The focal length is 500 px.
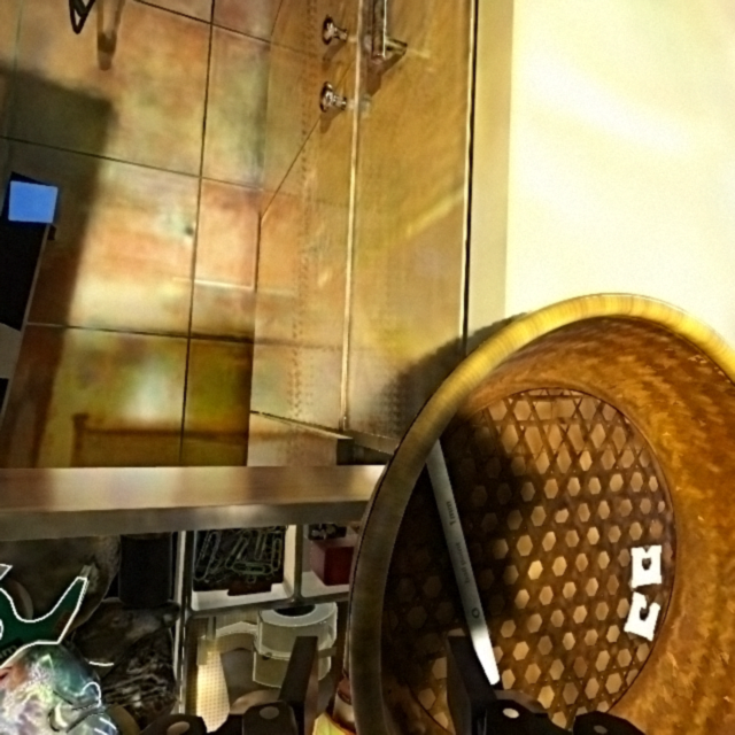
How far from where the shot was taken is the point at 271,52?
103.2cm

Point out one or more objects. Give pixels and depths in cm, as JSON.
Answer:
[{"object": "white bread clip", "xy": [629, 625], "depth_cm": 26.5}, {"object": "open wooden drawer", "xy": [258, 495], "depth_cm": 29.9}]

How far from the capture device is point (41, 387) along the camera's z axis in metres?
0.972

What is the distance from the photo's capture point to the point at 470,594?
22.2 cm

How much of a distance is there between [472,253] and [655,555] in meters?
0.197

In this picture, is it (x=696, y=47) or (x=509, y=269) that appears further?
(x=696, y=47)

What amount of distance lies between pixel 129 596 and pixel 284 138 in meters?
0.756

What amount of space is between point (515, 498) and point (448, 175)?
209 mm

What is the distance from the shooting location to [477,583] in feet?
0.763

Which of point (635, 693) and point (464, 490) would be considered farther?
point (635, 693)

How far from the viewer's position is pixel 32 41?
992mm

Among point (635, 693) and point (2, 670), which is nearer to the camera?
point (635, 693)

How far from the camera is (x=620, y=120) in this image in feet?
0.957

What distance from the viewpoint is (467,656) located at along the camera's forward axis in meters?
0.144

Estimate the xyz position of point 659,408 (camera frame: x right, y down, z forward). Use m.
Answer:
(0.159, 0.022, 0.271)

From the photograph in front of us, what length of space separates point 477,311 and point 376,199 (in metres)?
0.209

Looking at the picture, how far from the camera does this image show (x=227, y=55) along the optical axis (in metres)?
1.137

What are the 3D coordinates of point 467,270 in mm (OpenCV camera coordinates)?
(62, -59, 304)
